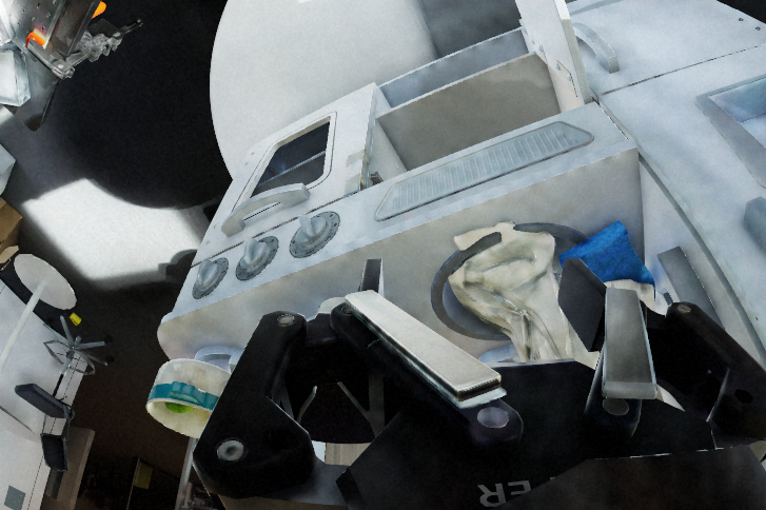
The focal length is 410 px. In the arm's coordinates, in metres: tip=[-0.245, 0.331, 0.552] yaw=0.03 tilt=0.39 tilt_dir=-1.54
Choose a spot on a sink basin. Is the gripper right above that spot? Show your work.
Sink basin: pixel (445, 313)
Going straight down, the gripper lands at: (419, 6)
Gap right in the picture ≈ 0.013 m
Gap up in the picture ≈ -0.187 m
Picture right, in the arm's axes = (cos(yaw), sin(yaw)) = (cos(0.03), sin(0.03)) = (1.000, 0.030)
Picture up, in the arm's axes = (-sin(yaw), cos(yaw)) = (-0.030, 1.000)
Move = gap right × picture right + gap up × picture up = 0.013 × (1.000, 0.030) + (-0.187) × (-0.030, 1.000) = (0.019, -0.187) m
New position = tip + move = (-0.245, 0.331) + (0.019, -0.187) = (-0.226, 0.144) m
Distance to move = √(0.019² + (-0.187)²) = 0.188 m
Lined up (within 0.02 m)? 0.188 ≥ 0.02, so no
